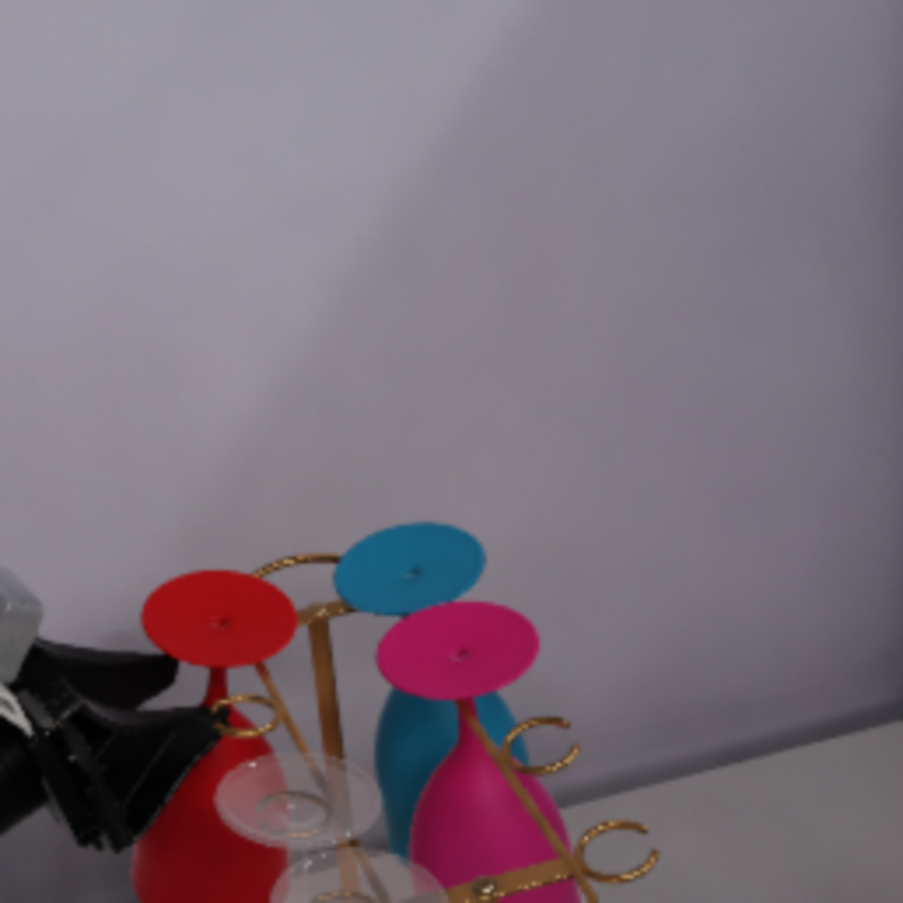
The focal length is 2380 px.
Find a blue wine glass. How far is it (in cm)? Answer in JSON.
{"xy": [418, 582], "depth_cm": 117.2}
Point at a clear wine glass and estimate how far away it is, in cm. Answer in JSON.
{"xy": [278, 785], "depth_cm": 103.6}
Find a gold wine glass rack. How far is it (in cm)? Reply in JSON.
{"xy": [554, 873], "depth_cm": 96.6}
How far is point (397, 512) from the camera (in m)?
1.502
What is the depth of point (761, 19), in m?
1.462
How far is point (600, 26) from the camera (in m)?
1.431
